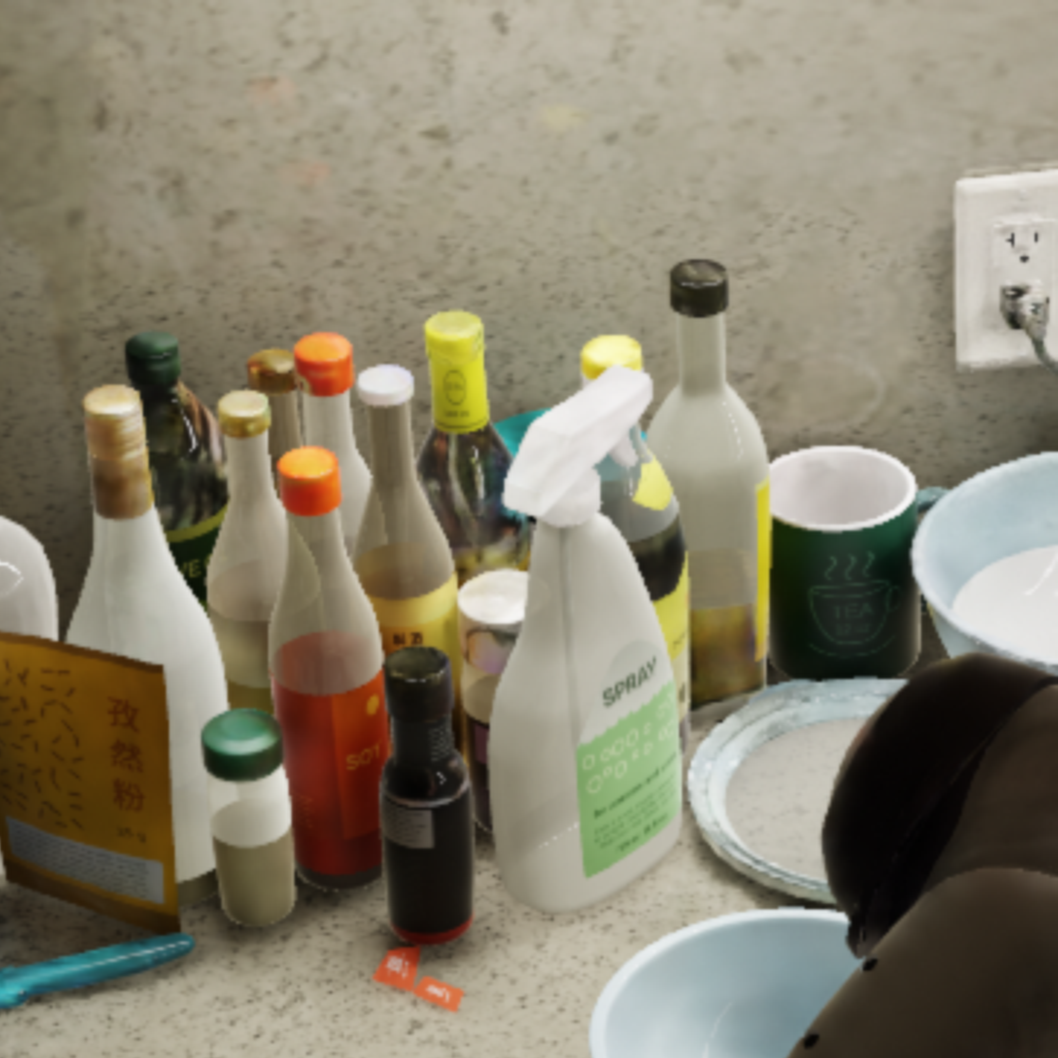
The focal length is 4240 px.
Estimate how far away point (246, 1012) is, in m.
2.126
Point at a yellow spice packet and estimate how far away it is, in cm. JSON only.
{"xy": [80, 750], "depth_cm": 214.4}
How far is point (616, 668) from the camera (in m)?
2.119
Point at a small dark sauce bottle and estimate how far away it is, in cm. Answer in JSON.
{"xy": [435, 785], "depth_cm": 210.5}
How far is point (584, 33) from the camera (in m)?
2.202
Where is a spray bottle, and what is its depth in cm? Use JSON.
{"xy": [622, 770], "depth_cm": 214.1}
